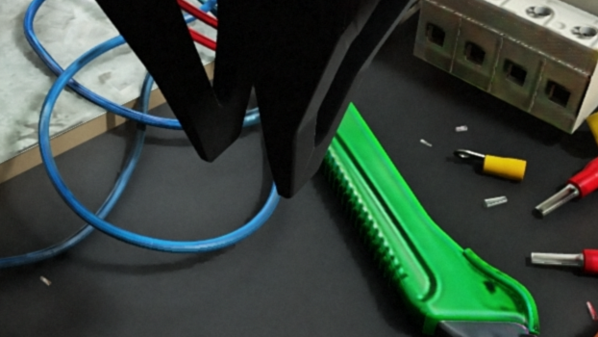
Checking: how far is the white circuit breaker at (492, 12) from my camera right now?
32.9 cm

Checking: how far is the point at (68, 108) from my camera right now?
33.8 cm

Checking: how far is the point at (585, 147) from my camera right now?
34.6 cm

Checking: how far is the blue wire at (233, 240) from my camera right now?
28.9 cm

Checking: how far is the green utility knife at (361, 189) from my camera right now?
30.7 cm

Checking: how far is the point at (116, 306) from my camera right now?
28.3 cm

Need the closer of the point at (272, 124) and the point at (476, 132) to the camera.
the point at (272, 124)

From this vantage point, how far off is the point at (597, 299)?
29.2 cm

